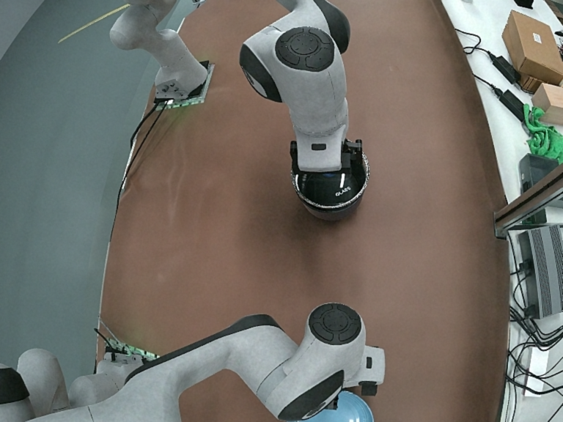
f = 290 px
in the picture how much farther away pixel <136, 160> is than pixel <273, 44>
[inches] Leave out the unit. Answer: 24.9
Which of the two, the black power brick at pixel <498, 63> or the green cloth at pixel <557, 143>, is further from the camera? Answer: black power brick
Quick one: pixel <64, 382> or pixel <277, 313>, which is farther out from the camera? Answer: pixel <277, 313>
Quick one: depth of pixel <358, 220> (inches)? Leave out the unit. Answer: 28.0
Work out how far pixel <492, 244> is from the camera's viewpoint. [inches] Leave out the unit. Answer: 24.0
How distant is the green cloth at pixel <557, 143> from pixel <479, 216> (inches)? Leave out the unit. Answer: 14.3
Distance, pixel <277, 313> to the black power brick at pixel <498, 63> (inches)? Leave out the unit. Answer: 42.3
